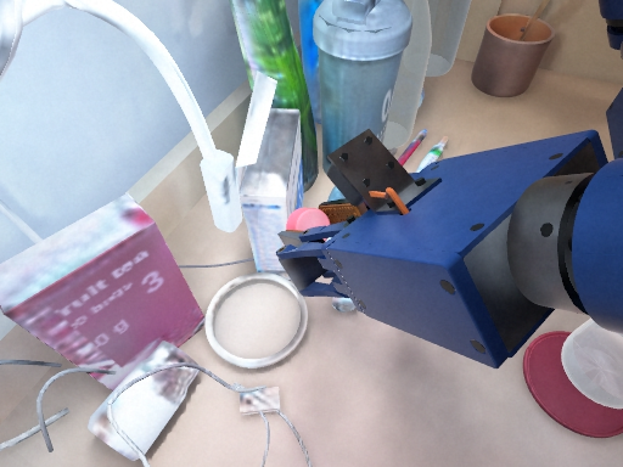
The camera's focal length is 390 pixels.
Is it the case that the small white block at (262, 401) lies farther from the camera than the white ring at (258, 315)?
Options: Yes | No
No
For this image, determine the depth of the surface at (551, 363).
Options: 0.356 meters | 0.721 meters
0.356 meters
How far from the camera would you say the brown mug at (503, 62) is?
Options: 0.820 meters | 0.403 meters | 0.575 meters
0.575 meters
what depth is the surface at (585, 302) at
Options: 0.098 meters | 0.160 meters
0.098 meters
Tell me: the surface at (611, 200) or the surface at (503, 159), which is nearer the camera?
Options: the surface at (611, 200) | the surface at (503, 159)
the surface at (611, 200)
Compare the depth of the surface at (107, 347) and the surface at (352, 26); which is closer to the camera?
Options: the surface at (352, 26) | the surface at (107, 347)
the surface at (107, 347)
Could you work out the distance between the white ring at (258, 315) and the surface at (352, 26)?
Options: 0.707 meters | 0.288 meters | 0.451 meters
0.288 meters
